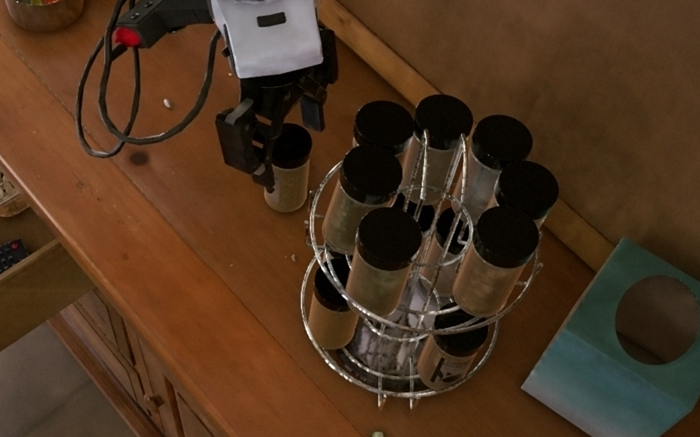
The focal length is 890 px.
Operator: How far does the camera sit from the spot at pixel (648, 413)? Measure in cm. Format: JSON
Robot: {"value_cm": 71.3}
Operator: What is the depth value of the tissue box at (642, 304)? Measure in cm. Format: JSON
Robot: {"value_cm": 79.9}
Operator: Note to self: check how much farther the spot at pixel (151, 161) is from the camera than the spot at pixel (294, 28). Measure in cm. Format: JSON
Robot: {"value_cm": 26.9}
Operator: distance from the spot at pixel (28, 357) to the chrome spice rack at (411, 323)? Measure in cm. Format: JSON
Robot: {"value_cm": 110.6}
